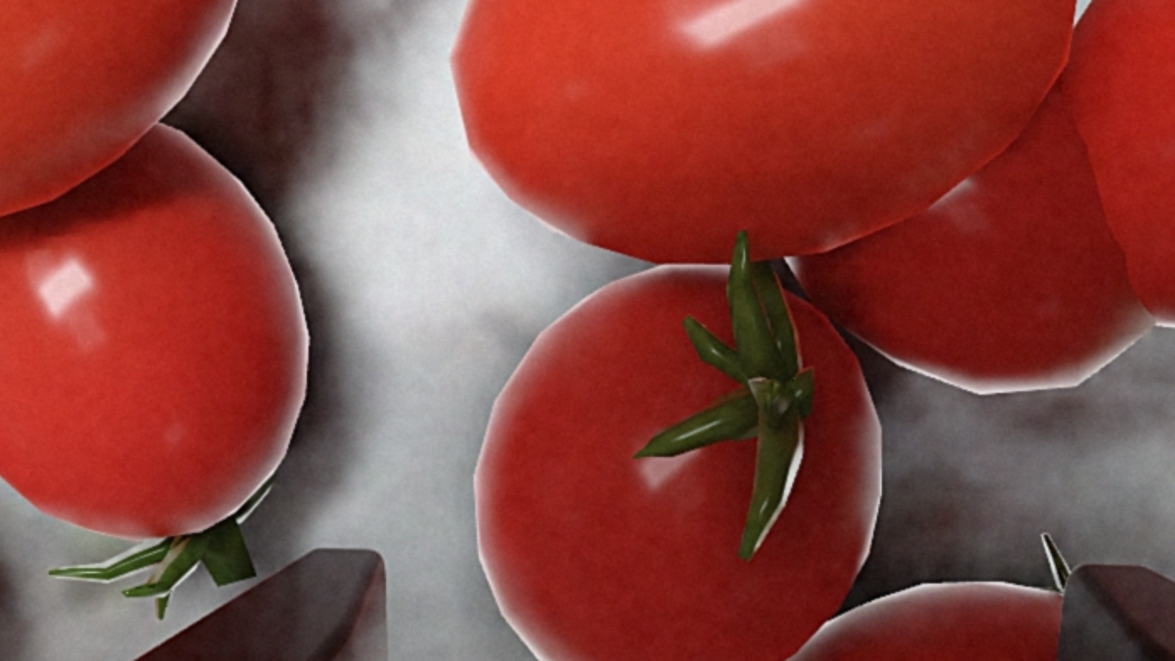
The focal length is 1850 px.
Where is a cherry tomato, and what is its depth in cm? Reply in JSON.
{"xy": [708, 449], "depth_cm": 11.1}
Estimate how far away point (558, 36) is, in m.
0.104
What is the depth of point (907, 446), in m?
0.137
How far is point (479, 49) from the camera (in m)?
0.109
